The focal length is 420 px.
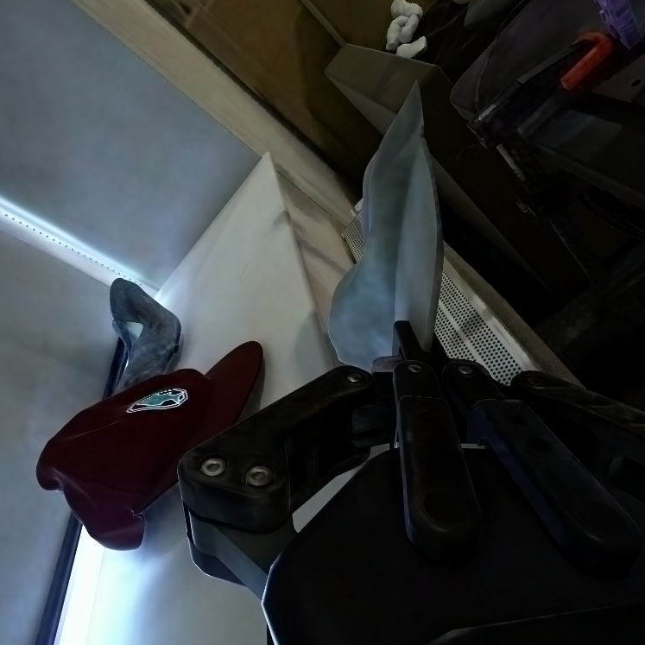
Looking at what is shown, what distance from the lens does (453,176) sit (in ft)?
2.61

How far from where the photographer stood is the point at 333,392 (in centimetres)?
11.1

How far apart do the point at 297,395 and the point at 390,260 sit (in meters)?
0.11

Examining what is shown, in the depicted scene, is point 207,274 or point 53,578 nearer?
point 53,578

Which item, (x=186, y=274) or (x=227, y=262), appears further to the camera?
(x=186, y=274)

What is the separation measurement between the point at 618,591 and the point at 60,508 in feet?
1.98

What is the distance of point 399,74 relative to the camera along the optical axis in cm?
76.8

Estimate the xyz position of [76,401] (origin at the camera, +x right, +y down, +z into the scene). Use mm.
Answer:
(-371, 120, 634)

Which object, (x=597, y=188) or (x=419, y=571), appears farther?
(x=597, y=188)

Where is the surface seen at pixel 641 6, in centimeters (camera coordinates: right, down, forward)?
(20.5, -20.3, 27.3)

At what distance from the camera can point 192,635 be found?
0.31 meters

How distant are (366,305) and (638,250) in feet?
3.49

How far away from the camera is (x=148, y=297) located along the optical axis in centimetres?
63.2

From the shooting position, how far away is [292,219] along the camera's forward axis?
664 millimetres

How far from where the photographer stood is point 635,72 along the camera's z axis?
0.930 feet

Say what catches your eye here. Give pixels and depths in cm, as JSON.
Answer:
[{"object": "grey cloth", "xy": [150, 355], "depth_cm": 59.6}, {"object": "red cap", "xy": [132, 452], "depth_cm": 36.2}]

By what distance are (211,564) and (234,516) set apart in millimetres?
17

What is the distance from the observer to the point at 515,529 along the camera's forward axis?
0.07m
